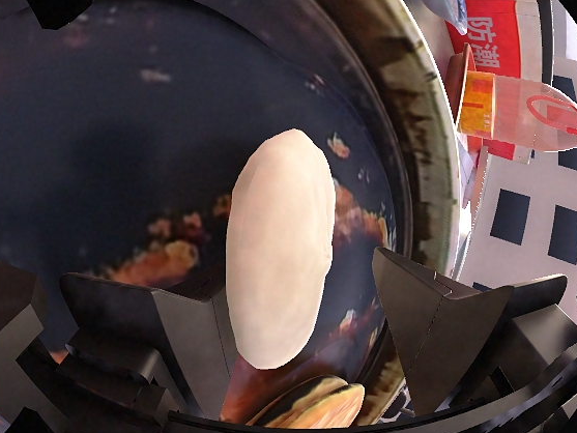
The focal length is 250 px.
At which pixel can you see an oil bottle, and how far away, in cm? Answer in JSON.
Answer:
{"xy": [488, 108], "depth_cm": 26.3}

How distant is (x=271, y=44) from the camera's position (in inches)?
4.08

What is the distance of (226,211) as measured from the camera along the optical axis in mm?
114

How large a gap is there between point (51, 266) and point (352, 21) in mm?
177

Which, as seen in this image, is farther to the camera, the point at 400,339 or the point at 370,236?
the point at 370,236

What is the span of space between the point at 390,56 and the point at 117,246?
6.43 inches

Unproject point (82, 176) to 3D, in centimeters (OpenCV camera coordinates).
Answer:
(-7.7, -1.5, 7.1)

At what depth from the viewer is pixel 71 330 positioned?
7.5 cm

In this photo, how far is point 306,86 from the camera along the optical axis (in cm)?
12.6

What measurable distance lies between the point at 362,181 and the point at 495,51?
406 millimetres

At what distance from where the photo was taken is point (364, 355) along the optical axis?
0.26 meters

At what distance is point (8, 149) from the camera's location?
4.8 cm

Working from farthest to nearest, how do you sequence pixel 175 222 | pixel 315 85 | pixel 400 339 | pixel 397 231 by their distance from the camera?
pixel 397 231
pixel 315 85
pixel 175 222
pixel 400 339

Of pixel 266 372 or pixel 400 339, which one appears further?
pixel 266 372

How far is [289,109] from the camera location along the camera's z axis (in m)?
0.12

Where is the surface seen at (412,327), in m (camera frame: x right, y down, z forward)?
(0.041, 0.036, 0.070)

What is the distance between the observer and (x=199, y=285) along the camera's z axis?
0.07 metres

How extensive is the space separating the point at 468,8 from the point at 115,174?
1.616ft
